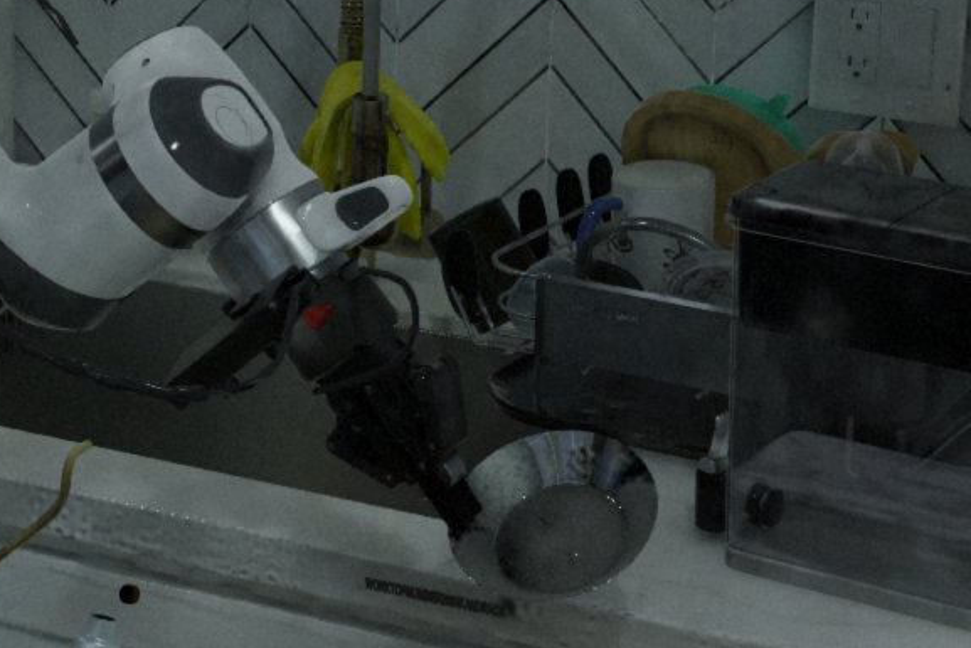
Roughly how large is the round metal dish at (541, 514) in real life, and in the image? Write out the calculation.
Real span ≈ 13.2 cm
Edge pixels: (457, 563), (647, 468)
Span in the image = sqrt((647 - 457)^2 + (563 - 468)^2) = 212 px
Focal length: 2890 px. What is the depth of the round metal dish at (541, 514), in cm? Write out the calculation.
Distance = focal length * real span / span in the image = 2890 * 13.2 / 212 = 179.9 cm
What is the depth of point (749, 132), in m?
2.27
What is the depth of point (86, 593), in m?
2.06
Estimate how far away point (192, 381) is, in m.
1.77
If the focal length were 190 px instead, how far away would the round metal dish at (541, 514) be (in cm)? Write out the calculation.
Distance = focal length * real span / span in the image = 190 * 13.2 / 212 = 11.8 cm
